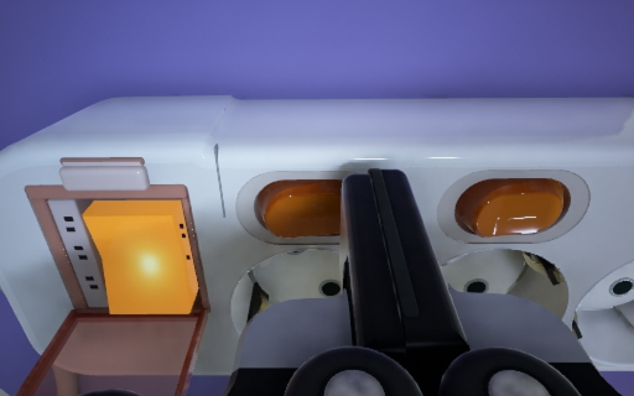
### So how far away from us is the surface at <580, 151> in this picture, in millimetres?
83 millimetres

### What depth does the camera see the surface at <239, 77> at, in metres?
0.114 metres

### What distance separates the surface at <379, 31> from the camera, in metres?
0.108 metres

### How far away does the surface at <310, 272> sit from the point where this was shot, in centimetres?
12.0 centimetres

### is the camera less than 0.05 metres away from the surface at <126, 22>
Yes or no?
no

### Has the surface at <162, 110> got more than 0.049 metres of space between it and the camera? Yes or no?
yes

